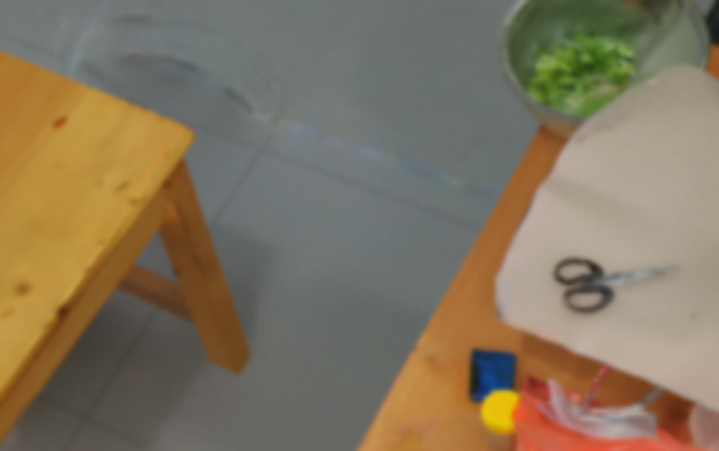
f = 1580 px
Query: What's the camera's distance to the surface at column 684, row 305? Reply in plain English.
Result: The distance between the lens and the surface at column 684, row 305 is 5.3 feet.
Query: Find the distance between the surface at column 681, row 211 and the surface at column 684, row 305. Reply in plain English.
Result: Going straight from the surface at column 681, row 211 to the surface at column 684, row 305 covers 0.4 feet.
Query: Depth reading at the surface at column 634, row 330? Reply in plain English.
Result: Judging by eye, the surface at column 634, row 330 is 5.3 feet from the camera.
